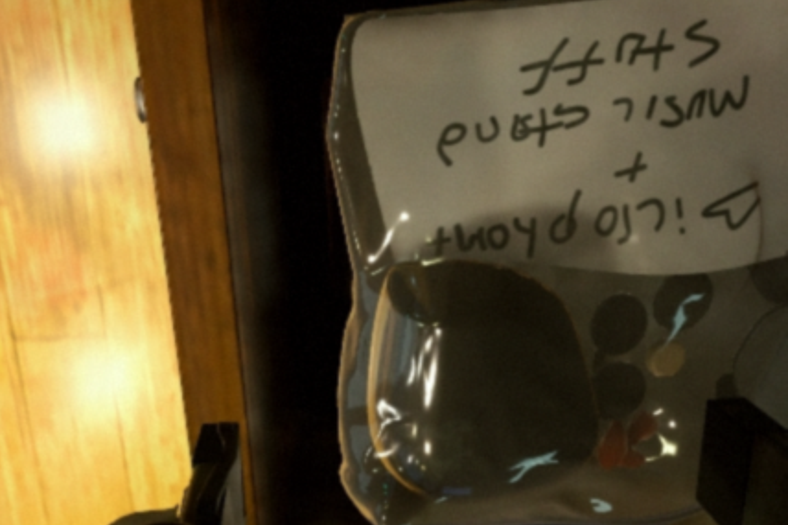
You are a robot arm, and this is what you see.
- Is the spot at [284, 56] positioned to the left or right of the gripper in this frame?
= left
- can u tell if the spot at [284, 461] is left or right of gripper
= left
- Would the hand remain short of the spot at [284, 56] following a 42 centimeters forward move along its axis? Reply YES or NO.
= NO
